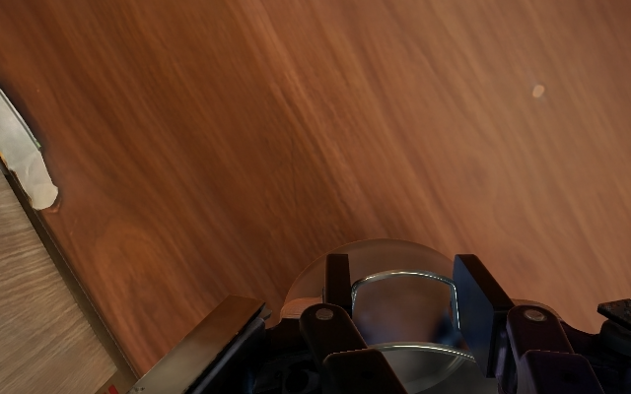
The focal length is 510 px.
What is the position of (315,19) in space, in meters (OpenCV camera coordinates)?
(0.000, -0.090, 0.258)

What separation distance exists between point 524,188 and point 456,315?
0.127 m

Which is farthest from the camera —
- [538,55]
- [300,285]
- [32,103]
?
[32,103]

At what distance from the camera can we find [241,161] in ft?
0.894

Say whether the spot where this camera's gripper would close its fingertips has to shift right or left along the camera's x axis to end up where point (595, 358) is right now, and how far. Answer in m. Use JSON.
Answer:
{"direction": "right", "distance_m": 0.037}

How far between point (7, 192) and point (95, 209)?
4.9 centimetres

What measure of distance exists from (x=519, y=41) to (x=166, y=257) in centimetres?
21.7

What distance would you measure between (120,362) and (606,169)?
0.290 meters

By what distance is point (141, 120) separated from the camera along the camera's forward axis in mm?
274

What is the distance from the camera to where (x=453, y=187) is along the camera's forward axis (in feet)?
0.866

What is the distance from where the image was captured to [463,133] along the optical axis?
0.259 meters

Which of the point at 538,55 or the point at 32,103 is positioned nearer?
the point at 538,55

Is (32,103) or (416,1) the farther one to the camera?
(32,103)

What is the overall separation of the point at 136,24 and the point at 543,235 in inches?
9.42

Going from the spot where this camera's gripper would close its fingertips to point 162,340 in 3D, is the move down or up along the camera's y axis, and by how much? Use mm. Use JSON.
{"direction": "down", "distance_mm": 55}

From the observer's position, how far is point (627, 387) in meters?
0.117

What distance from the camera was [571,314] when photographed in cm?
26.8

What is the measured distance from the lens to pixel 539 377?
0.312 ft

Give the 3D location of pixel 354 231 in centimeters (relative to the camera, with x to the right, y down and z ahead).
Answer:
(2.1, 1.9, 27.3)

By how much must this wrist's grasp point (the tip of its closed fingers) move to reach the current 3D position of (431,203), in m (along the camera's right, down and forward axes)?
(0.033, -0.024, 0.096)

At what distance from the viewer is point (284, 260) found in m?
0.279

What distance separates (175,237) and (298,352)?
18.1cm

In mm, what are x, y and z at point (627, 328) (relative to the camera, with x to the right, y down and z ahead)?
(71, 30, 115)

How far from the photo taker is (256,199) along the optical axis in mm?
275

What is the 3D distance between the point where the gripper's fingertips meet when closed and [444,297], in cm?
2.2

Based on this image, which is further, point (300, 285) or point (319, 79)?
point (319, 79)

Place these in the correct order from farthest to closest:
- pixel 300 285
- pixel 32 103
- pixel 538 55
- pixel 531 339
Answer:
pixel 32 103
pixel 538 55
pixel 300 285
pixel 531 339
